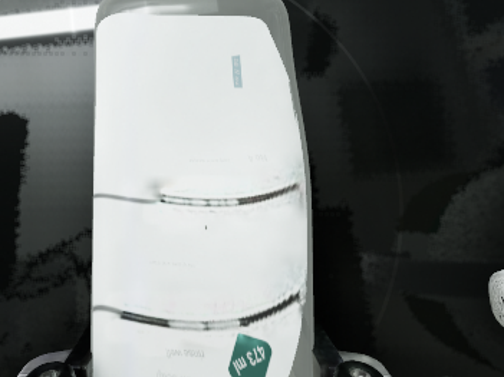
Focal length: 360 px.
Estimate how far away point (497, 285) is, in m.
0.12
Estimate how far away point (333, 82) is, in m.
0.17
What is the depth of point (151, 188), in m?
0.10
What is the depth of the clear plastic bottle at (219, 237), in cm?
10.7
